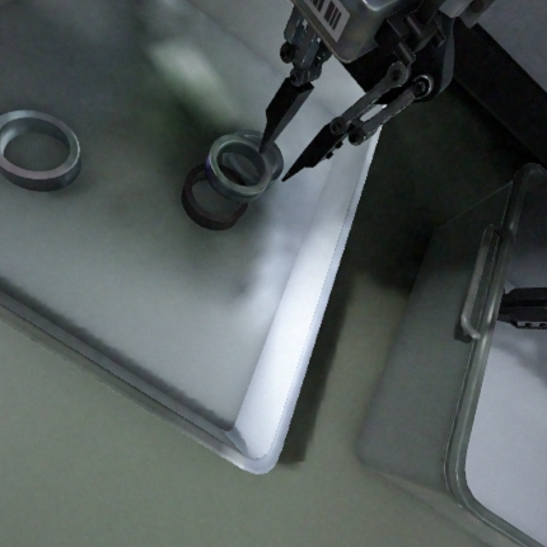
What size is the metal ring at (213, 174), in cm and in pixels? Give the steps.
Actual span ≈ 5.1 cm
Edges: (208, 154), (268, 184)
Span in the image = √((268 − 208)² + (184 − 154)²) = 67 px
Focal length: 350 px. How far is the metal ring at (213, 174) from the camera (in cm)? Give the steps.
Depth = focal length × actual span / span in the image = 350 × 5.1 / 67 = 26.6 cm
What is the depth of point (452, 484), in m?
0.19
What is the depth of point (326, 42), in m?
0.14
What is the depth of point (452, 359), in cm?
25.3
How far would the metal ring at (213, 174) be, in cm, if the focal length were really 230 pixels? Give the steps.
Depth = focal length × actual span / span in the image = 230 × 5.1 / 67 = 17.5 cm
